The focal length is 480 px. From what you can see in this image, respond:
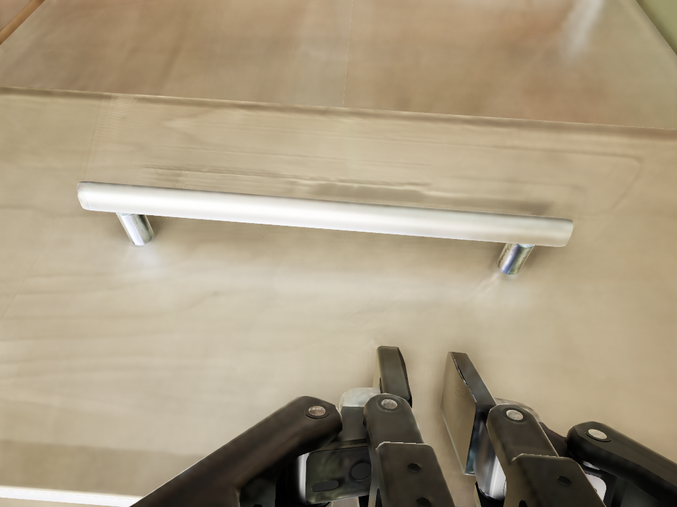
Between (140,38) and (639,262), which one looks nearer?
(639,262)

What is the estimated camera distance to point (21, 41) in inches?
21.88

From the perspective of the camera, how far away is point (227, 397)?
0.547 feet

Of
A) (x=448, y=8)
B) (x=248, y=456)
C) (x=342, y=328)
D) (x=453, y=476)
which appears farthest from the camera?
(x=448, y=8)

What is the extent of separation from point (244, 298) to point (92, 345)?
5.8cm

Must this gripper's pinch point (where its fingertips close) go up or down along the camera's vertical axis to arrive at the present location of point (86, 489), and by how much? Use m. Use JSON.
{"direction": "down", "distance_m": 0.030}

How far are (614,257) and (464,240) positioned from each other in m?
0.07

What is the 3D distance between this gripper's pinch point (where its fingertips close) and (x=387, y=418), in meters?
0.06

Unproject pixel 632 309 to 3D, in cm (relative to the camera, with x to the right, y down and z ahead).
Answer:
(11.8, 2.2, 19.3)

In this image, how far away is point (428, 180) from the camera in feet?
0.76

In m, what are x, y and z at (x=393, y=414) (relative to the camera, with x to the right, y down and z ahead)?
(0.013, 0.039, 0.115)

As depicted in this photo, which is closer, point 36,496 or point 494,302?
point 36,496

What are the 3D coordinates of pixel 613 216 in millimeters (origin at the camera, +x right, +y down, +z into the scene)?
(128, -17, 222)

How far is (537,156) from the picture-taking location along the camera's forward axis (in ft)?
0.80

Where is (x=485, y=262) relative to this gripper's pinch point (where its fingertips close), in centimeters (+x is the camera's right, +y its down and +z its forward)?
(3.5, -3.9, 3.8)

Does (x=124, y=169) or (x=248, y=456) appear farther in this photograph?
(x=124, y=169)

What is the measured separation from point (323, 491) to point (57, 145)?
0.710 ft

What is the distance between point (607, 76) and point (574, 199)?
0.42m

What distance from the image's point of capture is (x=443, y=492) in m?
0.08

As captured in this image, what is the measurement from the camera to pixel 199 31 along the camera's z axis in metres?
0.59

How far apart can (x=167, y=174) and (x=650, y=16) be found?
0.73m

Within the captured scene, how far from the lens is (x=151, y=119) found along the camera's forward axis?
0.25m

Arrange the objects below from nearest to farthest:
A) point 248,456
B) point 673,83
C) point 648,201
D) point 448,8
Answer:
point 248,456 < point 648,201 < point 673,83 < point 448,8

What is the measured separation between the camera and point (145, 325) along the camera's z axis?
0.599 feet

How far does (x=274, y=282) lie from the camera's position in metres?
0.20

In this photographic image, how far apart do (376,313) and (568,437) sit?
0.09 m

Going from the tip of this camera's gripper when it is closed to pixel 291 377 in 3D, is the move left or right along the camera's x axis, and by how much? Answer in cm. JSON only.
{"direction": "left", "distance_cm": 4.4}
